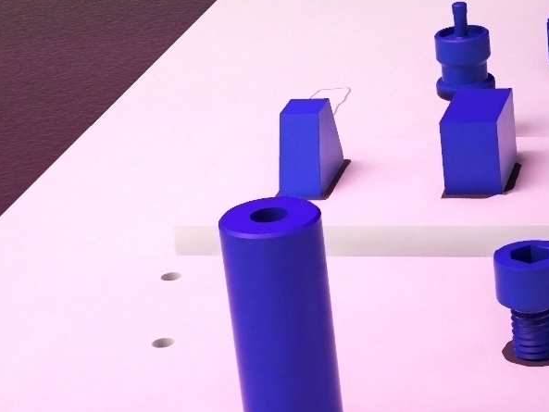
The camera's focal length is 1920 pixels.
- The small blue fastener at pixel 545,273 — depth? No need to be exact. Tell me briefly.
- Around 32 cm.
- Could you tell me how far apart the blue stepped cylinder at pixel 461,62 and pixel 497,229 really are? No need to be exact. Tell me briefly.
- Best guess: 7 cm.
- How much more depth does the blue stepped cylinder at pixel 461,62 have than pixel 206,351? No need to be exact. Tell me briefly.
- About 10 cm.
